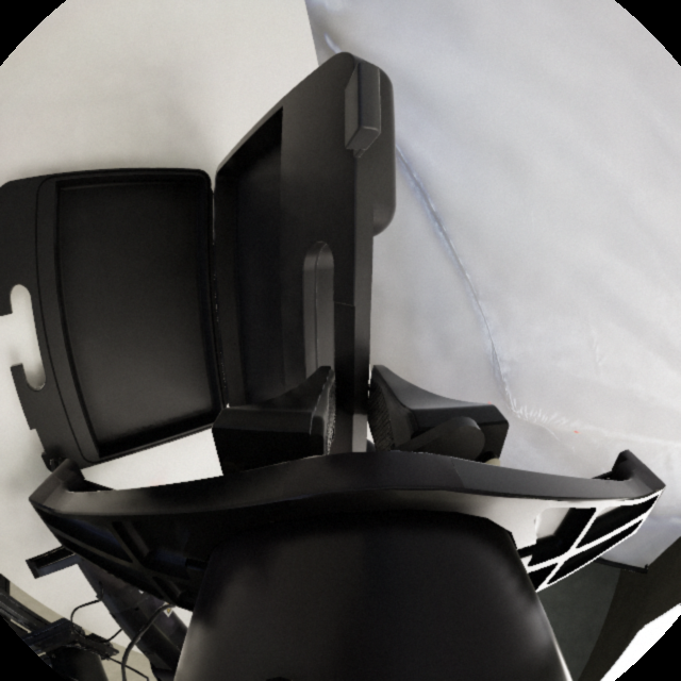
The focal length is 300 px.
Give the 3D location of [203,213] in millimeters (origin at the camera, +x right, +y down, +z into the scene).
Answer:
(-133, -124, 255)

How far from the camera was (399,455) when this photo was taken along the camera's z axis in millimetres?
36

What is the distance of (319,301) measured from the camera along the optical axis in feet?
0.478

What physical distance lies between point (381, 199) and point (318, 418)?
86 millimetres

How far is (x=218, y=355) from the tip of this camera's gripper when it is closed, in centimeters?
21.5

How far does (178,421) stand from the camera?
0.294 metres

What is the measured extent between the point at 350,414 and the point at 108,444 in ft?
0.928

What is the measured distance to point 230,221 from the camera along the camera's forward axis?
263 millimetres

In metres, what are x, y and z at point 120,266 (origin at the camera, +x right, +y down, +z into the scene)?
(-0.206, -0.069, 0.225)

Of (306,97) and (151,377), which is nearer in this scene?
(306,97)

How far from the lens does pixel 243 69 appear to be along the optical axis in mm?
249

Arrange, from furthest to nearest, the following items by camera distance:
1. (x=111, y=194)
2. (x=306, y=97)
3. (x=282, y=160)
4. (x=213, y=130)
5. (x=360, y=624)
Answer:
(x=213, y=130) → (x=111, y=194) → (x=282, y=160) → (x=306, y=97) → (x=360, y=624)

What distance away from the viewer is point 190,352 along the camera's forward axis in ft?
0.967

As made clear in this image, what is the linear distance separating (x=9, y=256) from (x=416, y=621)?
31.2cm

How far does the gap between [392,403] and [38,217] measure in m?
0.293

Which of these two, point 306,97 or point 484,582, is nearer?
point 484,582

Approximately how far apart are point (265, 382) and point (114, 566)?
0.216 metres

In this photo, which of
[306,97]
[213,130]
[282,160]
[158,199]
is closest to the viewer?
[306,97]

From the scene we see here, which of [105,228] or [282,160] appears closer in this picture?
[282,160]

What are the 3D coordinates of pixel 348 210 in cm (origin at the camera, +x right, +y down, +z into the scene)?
(0.3, -4.7, 10.2)

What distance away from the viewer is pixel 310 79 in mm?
105

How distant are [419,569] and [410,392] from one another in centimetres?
6.1

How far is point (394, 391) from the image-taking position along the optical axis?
85mm

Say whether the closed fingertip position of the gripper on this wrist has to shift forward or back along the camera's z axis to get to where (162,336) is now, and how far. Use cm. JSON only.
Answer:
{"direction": "forward", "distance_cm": 14.1}

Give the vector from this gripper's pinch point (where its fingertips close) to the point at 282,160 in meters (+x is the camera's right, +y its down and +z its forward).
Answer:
(-0.035, -0.115, 0.007)

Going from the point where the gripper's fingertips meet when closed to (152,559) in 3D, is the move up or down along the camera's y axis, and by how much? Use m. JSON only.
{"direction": "down", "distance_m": 0.024}

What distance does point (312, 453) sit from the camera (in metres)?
0.055
